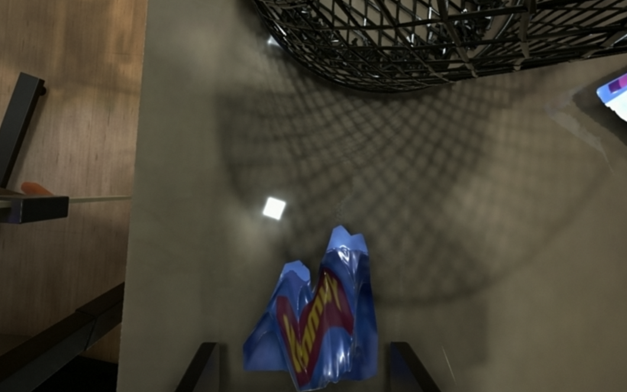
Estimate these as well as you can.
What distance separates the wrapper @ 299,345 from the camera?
Somewhere near 10.2cm.
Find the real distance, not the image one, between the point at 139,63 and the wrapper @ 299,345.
My estimate is 123.3cm.
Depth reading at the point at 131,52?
It's roughly 95.8cm from the lens.
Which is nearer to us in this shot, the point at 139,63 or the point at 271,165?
The point at 271,165.
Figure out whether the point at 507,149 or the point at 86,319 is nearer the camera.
The point at 507,149 is nearer the lens.
